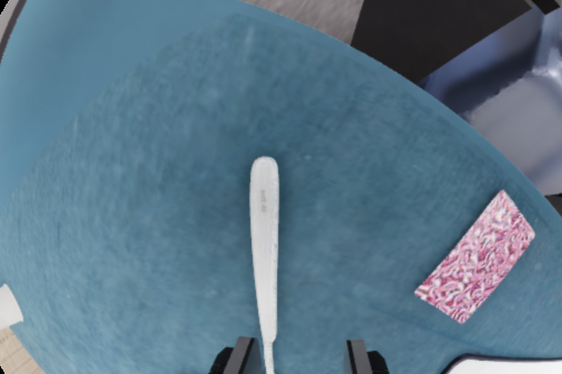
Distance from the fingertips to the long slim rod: 5.8 cm.
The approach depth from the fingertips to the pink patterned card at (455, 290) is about 5.8 cm.
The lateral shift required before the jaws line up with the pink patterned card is 9.9 cm to the right.
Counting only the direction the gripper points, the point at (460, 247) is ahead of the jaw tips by 5.7 cm.
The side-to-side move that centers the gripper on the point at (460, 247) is 9.4 cm to the right.
